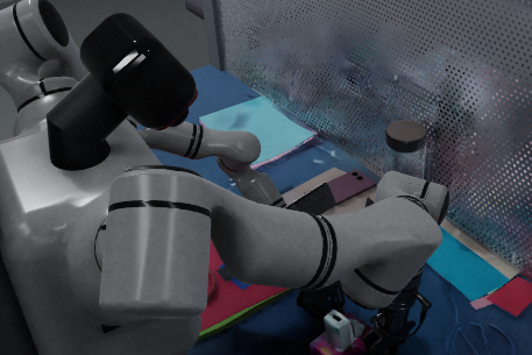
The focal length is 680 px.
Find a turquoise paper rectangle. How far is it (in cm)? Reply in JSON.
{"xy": [448, 260], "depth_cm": 126.7}
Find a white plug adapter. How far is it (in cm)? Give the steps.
Location: (345, 336)
Edges: (337, 311), (342, 348)
Size in the image = √((342 − 337)² + (348 − 311)²) = 37 px
Real size ≈ 6.0 cm
Depth = focal length × real size / size in the image = 680 × 6.0 / 37 = 110.3 cm
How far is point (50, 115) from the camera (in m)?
0.689
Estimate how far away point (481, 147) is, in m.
1.206
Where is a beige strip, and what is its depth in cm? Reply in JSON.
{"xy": [445, 225], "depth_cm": 134.7}
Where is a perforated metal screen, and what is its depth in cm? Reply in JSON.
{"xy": [275, 44], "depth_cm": 167.9}
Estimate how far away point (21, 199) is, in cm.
66.2
